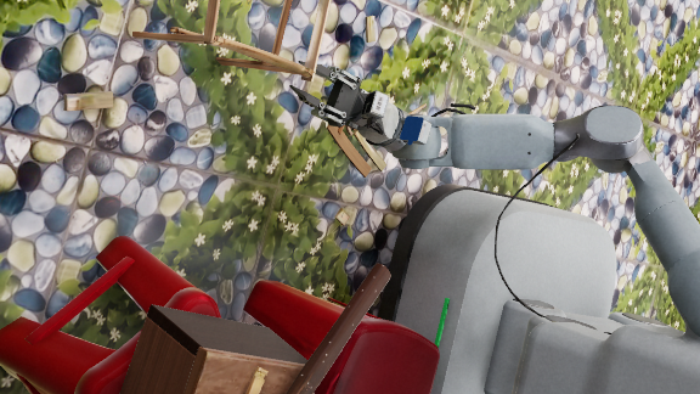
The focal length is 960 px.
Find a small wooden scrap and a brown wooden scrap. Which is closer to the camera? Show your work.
Small wooden scrap: at (89, 97), depth: about 149.0 cm
Brown wooden scrap: at (354, 158), depth: about 193.8 cm
Compare the depths: 149.0 < 193.8
Closer: small wooden scrap
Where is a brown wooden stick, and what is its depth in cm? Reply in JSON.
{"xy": [361, 300], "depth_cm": 142.9}
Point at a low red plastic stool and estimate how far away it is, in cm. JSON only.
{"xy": [57, 369], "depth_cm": 136.1}
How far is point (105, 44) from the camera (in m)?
1.51
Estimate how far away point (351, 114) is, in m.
1.63
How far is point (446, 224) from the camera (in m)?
1.94
